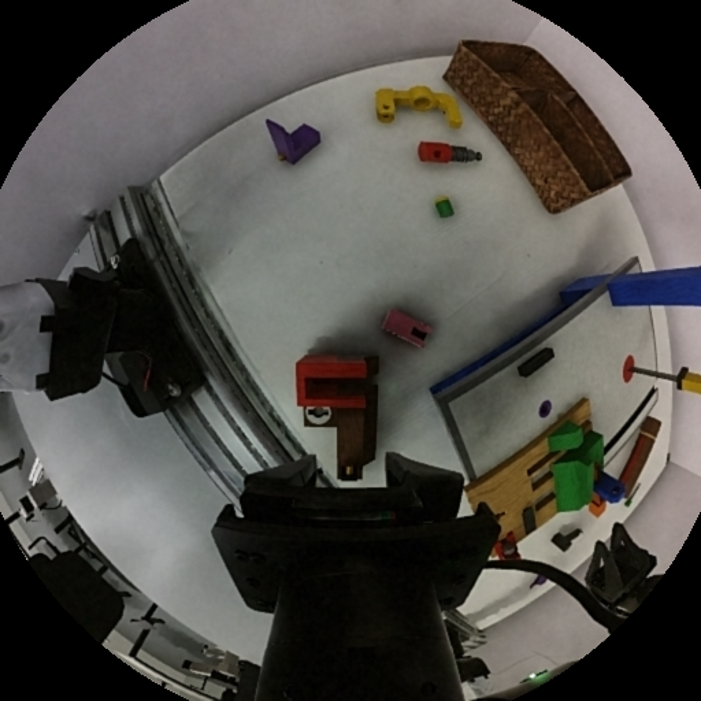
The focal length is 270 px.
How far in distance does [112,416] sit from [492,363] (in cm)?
44.0

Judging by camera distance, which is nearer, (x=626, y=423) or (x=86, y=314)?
(x=86, y=314)

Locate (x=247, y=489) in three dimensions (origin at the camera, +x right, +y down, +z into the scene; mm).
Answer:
(-40, 54, 89)

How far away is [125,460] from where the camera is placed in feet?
0.829

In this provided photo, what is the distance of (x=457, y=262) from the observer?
25.2 centimetres

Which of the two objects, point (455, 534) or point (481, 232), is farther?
point (481, 232)

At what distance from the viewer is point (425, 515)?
0.323ft

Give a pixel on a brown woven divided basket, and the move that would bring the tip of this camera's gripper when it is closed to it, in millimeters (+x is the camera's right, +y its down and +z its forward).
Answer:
(552, 148), offset (222, -301, 1)

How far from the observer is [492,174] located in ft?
0.790

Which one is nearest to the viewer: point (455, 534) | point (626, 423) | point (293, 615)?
point (293, 615)

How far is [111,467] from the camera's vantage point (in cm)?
25.4

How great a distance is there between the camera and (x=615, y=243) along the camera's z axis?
9.87 inches

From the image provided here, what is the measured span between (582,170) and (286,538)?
48.2 cm

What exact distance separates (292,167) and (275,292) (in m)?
0.142

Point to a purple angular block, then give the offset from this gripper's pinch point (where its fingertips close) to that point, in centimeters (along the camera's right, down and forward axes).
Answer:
(304,144), offset (-5.0, -29.2, 4.5)

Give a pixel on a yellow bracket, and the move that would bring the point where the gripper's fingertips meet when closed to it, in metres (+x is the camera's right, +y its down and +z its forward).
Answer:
[389, 103], offset (0.042, -0.358, 0.036)

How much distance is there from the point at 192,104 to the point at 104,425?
42.5cm

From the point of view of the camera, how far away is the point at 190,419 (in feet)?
0.817

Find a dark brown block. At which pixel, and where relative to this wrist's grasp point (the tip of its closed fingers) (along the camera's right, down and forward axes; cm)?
[351, 459], offset (-0.2, 2.2, 5.7)

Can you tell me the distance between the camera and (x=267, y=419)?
28.2cm

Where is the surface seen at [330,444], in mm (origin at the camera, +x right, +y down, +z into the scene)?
(-21, 99, 268)
